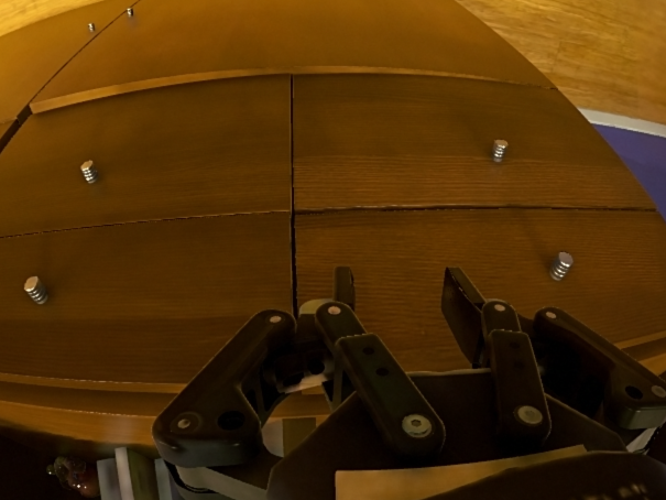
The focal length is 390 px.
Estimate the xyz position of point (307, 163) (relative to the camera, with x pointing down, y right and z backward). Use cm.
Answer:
(-6.8, -2.0, -29.9)

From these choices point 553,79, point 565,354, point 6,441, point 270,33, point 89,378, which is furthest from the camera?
point 553,79

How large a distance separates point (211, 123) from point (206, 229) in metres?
0.137

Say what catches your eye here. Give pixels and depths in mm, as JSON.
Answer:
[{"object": "cabinet door", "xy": [378, 4], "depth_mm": 607}, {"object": "drawer", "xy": [115, 156], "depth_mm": 309}]

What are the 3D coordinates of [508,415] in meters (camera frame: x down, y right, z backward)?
(0.034, 0.037, -0.071)

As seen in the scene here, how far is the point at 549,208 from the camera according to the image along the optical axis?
283 mm

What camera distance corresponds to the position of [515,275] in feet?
0.772

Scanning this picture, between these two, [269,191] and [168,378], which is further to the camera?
[269,191]

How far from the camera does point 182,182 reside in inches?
11.21

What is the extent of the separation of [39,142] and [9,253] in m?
0.172

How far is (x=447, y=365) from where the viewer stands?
19.7cm

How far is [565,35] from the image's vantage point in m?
1.023

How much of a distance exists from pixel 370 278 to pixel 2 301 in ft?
0.858

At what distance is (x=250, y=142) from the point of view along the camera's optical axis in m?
0.317

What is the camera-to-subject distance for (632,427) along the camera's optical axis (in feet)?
0.242

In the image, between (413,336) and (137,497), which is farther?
(137,497)

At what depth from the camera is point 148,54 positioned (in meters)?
0.441

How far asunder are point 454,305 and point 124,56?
0.533 m
